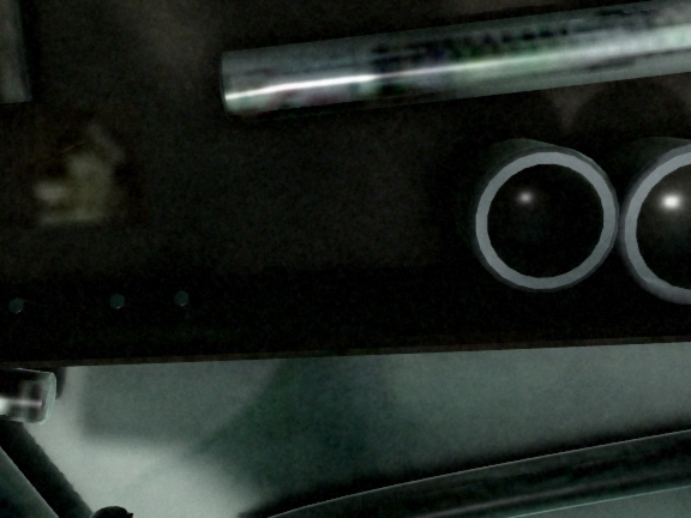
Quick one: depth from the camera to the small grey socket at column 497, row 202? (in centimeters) I'd say 14.7 cm.
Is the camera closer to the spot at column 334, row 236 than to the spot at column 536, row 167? No
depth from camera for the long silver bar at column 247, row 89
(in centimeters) It's roughly 14.5 cm from the lens.
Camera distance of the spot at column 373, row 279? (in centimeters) 16.4 cm from the camera.
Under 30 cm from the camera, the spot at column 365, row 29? Yes
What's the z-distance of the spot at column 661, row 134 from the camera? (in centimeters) Estimated at 16.0 cm.
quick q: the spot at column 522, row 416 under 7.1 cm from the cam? No
